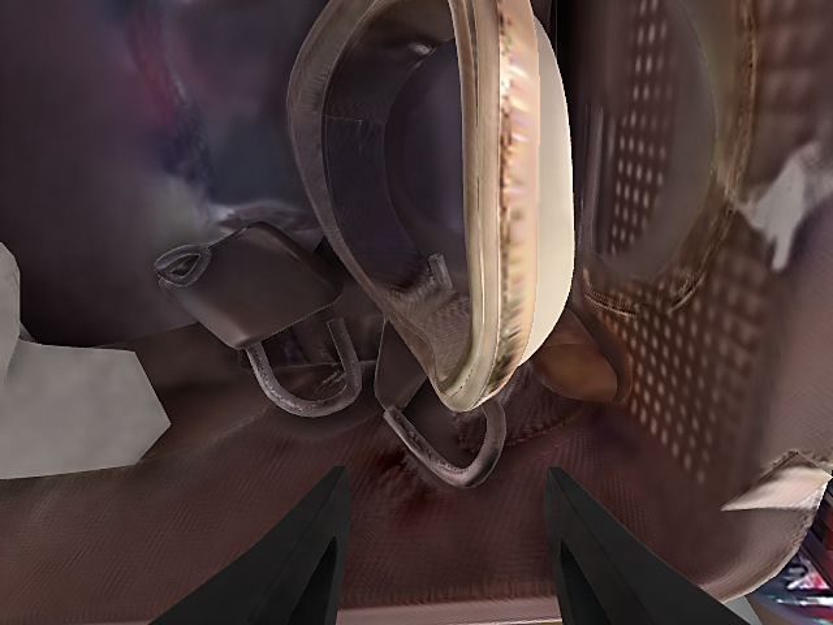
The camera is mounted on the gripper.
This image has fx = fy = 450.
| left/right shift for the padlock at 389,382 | Left by 0.019 m. |
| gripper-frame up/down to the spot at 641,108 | Up by 0.080 m. |
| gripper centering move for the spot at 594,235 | Right by 0.045 m, up by 0.044 m. |
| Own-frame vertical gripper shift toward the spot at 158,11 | Up. |
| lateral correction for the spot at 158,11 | Left. |
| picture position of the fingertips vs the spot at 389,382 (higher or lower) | Lower. |
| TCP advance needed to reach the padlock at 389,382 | 0.054 m. |
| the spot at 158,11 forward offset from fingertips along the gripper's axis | 0.050 m. |
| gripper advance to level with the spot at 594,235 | 0.061 m. |
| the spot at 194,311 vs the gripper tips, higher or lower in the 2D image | Higher. |
